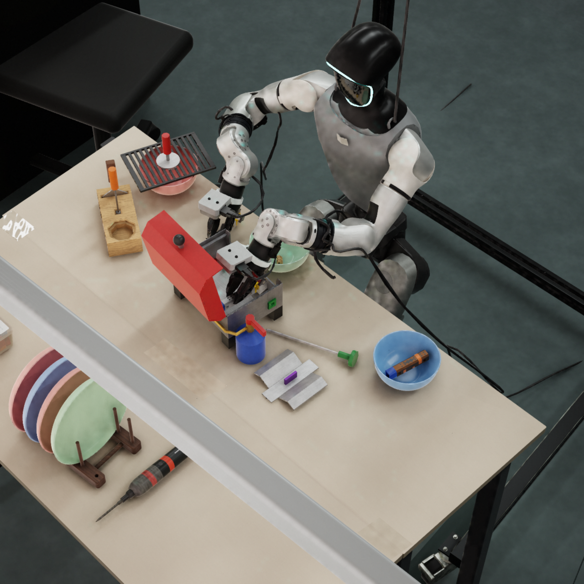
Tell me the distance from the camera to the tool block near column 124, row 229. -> 2.63 m
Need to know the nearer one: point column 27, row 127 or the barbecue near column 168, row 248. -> The barbecue near column 168, row 248
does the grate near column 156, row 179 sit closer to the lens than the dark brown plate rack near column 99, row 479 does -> No
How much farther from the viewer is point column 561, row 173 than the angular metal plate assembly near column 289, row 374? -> 1.46 m
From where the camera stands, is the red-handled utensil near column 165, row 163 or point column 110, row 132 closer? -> The red-handled utensil near column 165, row 163
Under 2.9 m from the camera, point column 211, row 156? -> No
